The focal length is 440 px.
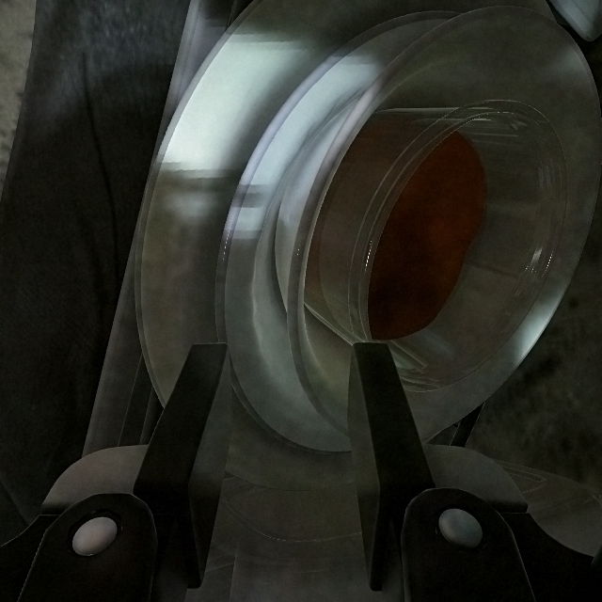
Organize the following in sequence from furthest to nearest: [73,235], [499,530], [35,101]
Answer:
1. [73,235]
2. [35,101]
3. [499,530]

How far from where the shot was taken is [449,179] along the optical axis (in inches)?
6.81

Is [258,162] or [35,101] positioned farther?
[35,101]

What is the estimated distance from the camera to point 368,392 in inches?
2.86

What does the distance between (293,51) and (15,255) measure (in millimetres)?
153

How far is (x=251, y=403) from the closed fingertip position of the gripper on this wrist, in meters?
0.068

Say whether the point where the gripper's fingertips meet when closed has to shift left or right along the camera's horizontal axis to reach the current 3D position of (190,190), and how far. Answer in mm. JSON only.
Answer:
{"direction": "left", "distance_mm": 28}

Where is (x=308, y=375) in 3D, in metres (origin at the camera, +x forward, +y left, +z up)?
(0.127, -0.002, -0.022)

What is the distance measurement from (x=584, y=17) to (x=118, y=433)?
1.253 ft

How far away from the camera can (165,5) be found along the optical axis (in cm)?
18.5

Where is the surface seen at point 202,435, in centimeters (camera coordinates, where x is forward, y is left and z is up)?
(6.4, 1.4, -2.0)

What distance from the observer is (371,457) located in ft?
0.210

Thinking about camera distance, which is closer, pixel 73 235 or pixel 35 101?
pixel 35 101

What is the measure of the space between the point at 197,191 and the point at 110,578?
0.319ft

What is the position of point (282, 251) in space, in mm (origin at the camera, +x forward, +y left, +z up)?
(138, 6, 16)

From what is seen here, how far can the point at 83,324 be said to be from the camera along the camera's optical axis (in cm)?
21.6

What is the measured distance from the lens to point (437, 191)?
0.173 meters

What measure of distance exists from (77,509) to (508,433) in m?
0.348

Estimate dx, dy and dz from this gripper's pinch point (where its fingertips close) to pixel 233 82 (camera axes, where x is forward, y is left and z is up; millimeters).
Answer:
(22, 15, 75)

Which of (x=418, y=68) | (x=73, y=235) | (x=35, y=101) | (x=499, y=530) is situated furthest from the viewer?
(x=73, y=235)

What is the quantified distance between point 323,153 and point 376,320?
0.086 metres

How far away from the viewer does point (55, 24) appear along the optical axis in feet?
0.556

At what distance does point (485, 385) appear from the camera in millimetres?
191

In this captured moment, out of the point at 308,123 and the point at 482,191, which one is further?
the point at 482,191

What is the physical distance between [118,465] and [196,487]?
0.038 feet

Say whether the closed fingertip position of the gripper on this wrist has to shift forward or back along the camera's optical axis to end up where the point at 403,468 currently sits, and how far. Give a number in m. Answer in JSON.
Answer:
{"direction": "back", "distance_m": 0.035}

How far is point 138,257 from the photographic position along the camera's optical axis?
12.2 cm
